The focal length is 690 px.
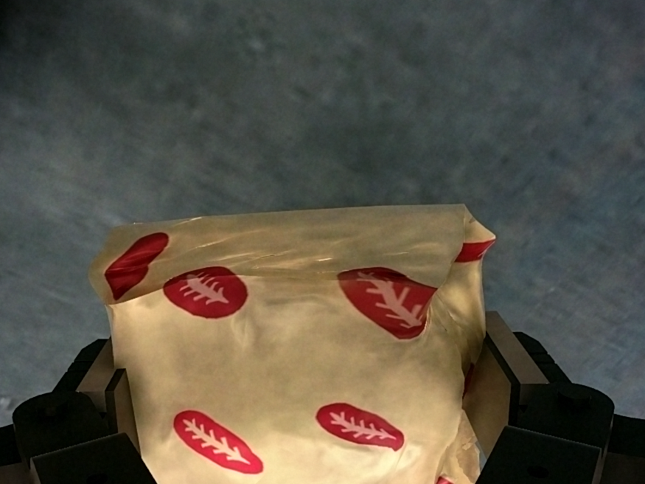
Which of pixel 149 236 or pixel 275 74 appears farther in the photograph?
pixel 275 74

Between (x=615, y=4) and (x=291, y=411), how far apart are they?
14.3 centimetres

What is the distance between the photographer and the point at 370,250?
124 millimetres

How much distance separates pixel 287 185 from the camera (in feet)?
0.70

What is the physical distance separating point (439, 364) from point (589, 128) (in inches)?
4.47

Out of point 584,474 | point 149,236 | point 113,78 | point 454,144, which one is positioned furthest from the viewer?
point 454,144

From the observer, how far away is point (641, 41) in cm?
20.1

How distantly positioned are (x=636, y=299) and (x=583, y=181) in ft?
0.19

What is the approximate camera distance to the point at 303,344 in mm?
127

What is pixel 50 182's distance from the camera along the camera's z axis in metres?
0.20

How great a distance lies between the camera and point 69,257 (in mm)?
217

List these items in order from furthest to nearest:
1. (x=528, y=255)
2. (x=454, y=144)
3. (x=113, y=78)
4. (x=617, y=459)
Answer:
(x=528, y=255), (x=454, y=144), (x=113, y=78), (x=617, y=459)

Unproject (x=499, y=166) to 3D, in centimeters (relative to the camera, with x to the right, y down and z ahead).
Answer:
(5.5, -2.3, 21.7)

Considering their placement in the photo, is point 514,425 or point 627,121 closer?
point 514,425

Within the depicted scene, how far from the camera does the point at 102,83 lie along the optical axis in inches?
7.45

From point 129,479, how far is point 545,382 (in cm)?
7.1

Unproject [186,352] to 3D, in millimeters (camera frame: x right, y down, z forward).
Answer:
(-25, 20, 125)

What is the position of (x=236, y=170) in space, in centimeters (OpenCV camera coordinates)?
(-2.6, -2.1, 20.8)

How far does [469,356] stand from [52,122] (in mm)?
131

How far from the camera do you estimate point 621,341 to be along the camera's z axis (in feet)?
0.86

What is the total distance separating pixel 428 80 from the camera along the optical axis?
0.20 meters

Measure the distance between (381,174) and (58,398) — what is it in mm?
129
